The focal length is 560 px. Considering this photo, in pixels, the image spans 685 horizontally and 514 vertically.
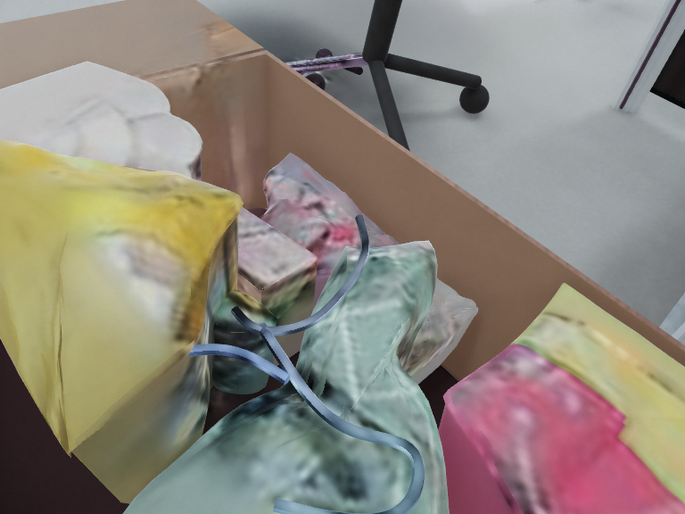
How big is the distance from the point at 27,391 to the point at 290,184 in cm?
23.9

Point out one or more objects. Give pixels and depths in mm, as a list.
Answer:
- black wheeled seat (379,35): 934 mm

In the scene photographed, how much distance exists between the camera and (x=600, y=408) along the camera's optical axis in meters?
0.25

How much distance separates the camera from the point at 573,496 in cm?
23.0

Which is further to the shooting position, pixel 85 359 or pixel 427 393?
pixel 427 393

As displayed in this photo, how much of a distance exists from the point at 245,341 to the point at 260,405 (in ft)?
0.29

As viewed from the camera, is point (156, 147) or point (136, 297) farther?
point (156, 147)

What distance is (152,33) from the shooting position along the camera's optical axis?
0.45 metres

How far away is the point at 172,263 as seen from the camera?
0.876ft

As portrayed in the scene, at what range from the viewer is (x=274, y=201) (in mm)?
431

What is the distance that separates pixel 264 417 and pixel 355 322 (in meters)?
0.06

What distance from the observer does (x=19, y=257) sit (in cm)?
25.1

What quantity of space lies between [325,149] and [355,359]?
0.749 feet

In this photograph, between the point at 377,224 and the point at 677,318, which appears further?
the point at 677,318

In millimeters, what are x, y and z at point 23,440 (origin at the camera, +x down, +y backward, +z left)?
(122, -371, 211)

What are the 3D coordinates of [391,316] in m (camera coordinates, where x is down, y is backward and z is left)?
(0.030, -0.285, -0.025)

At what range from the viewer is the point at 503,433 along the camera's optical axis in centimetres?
24.9

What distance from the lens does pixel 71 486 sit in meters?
0.35
